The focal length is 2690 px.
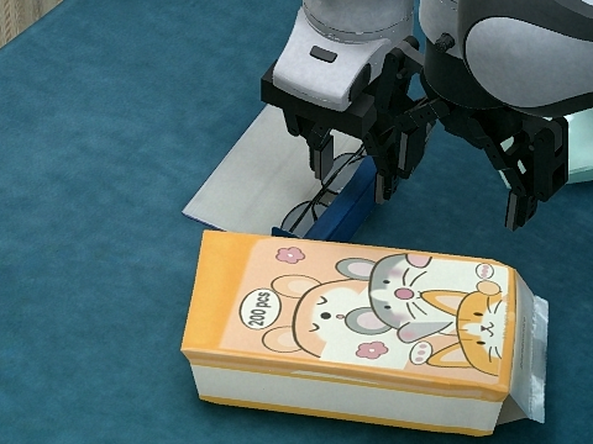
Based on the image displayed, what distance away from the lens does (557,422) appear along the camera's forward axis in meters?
2.157

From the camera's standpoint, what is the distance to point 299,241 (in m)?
2.185

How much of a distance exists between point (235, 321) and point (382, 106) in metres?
0.302

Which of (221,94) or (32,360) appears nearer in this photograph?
(32,360)

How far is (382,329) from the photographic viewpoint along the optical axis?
2119 millimetres

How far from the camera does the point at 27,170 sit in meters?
2.331

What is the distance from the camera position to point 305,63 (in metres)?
2.089

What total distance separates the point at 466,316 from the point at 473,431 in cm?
9.1

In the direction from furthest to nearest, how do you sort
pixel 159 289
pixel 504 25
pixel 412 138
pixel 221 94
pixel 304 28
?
1. pixel 221 94
2. pixel 159 289
3. pixel 304 28
4. pixel 412 138
5. pixel 504 25

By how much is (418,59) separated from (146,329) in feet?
1.505

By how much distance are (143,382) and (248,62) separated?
1.275 feet

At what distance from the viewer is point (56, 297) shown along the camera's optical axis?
7.320 feet

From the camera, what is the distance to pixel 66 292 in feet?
7.333

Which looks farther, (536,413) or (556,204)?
(556,204)

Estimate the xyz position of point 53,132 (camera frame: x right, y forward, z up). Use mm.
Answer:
(-213, 2364, 79)

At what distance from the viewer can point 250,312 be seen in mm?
2128

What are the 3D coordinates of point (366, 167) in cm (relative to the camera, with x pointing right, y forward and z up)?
(6.0, 229.8, 4.7)

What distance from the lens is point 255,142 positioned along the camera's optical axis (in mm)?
2360

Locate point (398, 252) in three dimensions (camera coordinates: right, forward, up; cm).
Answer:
(8.2, 217.9, -2.4)

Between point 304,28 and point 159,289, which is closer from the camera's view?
point 304,28

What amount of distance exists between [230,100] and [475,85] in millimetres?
641

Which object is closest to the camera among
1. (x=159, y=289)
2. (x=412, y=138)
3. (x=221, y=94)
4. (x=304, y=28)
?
(x=412, y=138)

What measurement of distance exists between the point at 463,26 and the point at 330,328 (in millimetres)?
540
